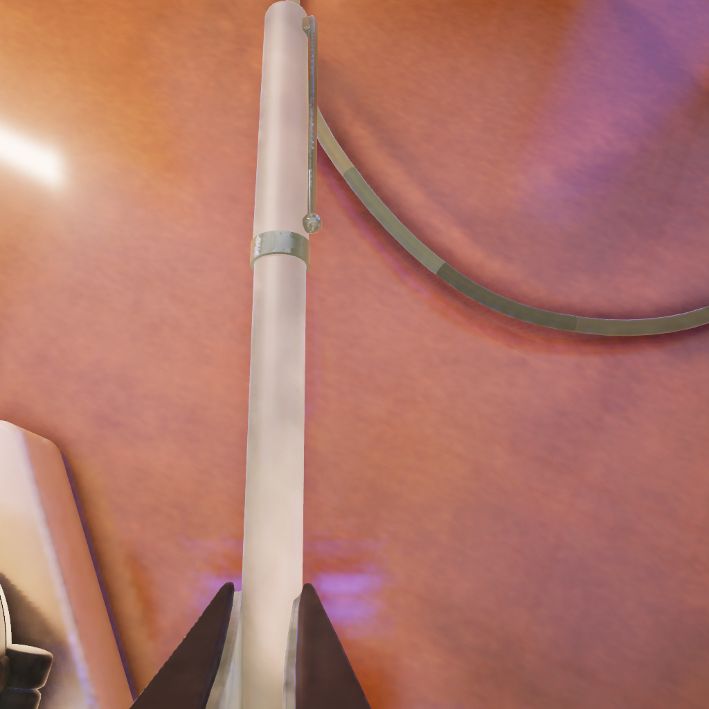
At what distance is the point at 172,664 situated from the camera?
84 millimetres

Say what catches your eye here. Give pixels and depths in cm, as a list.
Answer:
- pen (295, 216): 11.9 cm
- cable (340, 156): 18.7 cm

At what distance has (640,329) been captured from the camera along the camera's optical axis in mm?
177

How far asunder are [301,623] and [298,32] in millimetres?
104

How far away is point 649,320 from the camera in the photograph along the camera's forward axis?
17.8 cm

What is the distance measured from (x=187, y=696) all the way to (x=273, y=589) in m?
0.02

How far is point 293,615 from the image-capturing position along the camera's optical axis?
0.10 meters

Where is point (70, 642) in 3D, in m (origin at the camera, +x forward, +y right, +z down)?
(0.132, -0.053, 0.054)

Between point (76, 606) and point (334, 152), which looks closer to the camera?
point (76, 606)

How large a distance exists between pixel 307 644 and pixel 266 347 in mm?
44

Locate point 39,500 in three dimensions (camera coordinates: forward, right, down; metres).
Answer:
(0.140, -0.062, 0.029)

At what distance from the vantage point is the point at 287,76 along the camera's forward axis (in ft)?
0.42

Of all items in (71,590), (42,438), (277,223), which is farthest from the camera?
(42,438)

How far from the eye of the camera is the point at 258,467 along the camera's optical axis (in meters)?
0.10

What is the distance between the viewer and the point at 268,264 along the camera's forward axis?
116mm

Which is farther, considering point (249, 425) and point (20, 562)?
point (20, 562)

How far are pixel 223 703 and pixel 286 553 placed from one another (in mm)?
24

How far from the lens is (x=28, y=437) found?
0.15 m
